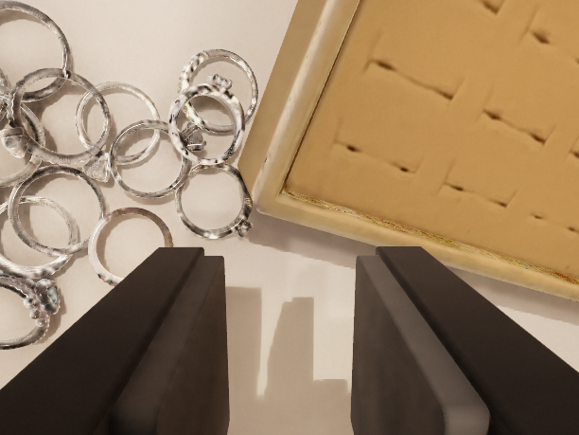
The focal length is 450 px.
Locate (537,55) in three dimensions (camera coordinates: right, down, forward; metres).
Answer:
(0.060, -0.039, 0.110)

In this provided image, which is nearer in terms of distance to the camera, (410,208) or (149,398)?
(149,398)

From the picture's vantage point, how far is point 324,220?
106 millimetres

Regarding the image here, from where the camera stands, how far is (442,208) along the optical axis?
4.81 inches

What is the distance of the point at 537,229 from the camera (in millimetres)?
137

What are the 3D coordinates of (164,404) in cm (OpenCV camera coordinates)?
(-0.9, 1.3, 3.1)

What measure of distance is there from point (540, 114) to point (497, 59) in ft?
0.07

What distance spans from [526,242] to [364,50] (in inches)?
3.20

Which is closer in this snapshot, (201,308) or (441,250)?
(201,308)

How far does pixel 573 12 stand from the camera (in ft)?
0.35

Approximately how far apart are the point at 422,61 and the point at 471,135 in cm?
2.5

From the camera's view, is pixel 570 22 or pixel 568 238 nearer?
pixel 570 22

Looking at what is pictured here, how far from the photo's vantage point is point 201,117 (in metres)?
0.12

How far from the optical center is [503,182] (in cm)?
12.5

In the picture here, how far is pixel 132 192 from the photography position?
111 millimetres

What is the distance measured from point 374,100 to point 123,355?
0.08 m

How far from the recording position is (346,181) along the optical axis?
110mm
